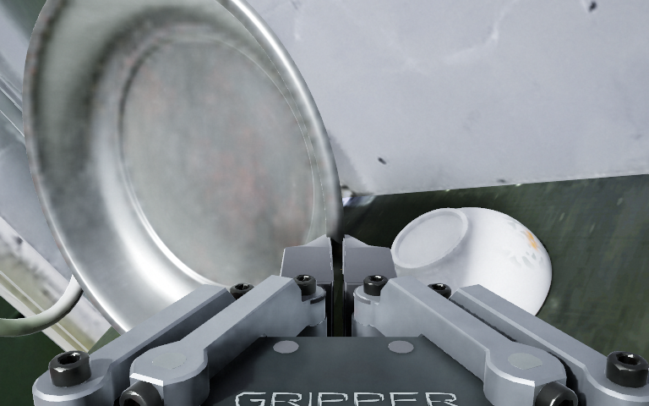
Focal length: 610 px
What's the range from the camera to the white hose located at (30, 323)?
Around 596 mm.
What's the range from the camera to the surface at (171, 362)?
Around 89 mm.
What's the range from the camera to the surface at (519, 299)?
Around 259 mm.
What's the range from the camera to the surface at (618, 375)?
Around 83 mm.
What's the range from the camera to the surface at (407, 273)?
Around 275 mm.
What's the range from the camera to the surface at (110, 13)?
Around 236 mm.
